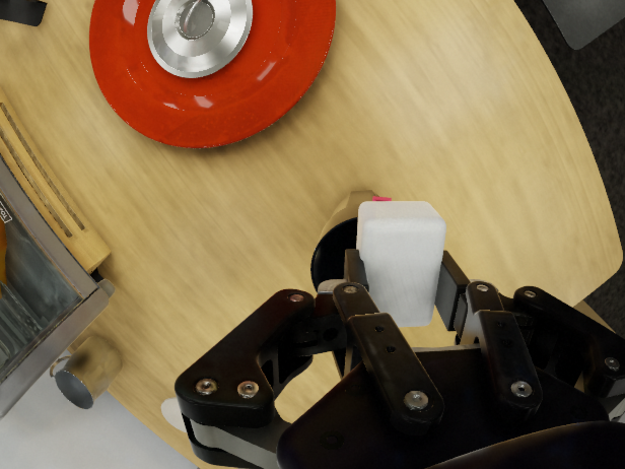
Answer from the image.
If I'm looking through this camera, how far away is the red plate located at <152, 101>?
32.0 cm

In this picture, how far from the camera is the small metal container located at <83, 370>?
39.3 cm

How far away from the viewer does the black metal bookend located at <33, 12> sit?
29.5 cm

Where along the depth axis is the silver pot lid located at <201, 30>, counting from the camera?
29.4 cm

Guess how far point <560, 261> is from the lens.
36.4 cm

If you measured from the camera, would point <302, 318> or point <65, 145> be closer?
Point <302, 318>

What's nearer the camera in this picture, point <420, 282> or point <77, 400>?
Point <420, 282>

